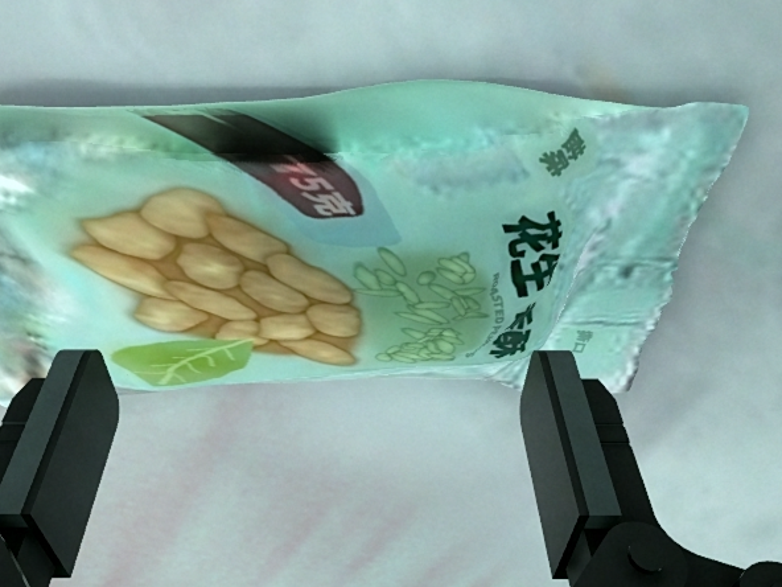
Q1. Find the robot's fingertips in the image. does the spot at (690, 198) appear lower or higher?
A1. higher

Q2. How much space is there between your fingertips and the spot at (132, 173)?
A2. 0.069 m

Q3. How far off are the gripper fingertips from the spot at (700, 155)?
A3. 0.122 m

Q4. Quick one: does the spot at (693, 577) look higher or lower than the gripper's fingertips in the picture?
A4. lower

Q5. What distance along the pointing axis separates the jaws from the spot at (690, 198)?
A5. 0.065 m

